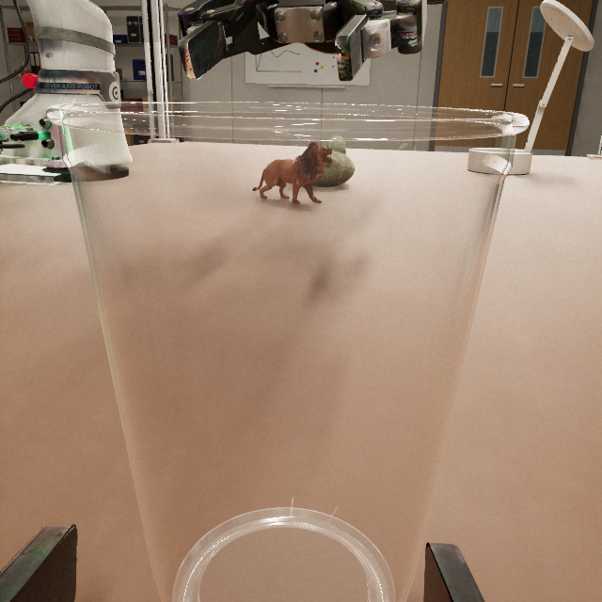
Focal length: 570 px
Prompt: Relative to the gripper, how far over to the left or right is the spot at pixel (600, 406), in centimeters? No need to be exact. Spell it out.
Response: Sixteen centimetres right.

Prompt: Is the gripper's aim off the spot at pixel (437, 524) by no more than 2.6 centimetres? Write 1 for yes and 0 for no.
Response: 0

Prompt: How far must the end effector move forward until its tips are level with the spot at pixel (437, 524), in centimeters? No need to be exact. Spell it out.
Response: Five centimetres.

